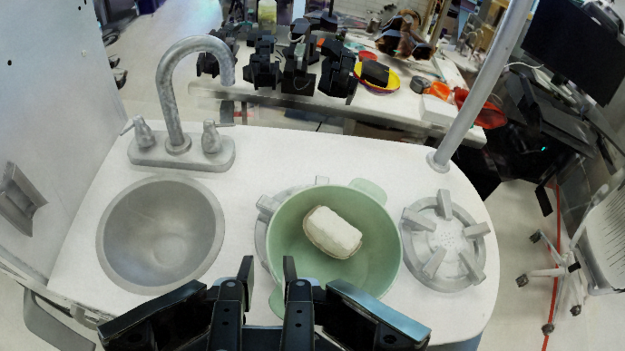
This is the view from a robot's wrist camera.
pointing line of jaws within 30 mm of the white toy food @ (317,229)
No.

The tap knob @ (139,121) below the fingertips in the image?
No.

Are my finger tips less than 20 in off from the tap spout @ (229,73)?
Yes.

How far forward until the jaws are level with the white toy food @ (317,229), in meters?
0.072 m.

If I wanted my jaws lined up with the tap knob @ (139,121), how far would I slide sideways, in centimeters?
17.4 cm left.

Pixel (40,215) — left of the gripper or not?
Yes.

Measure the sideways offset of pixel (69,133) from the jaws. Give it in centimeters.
25.4 cm left.

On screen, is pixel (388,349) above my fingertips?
No.

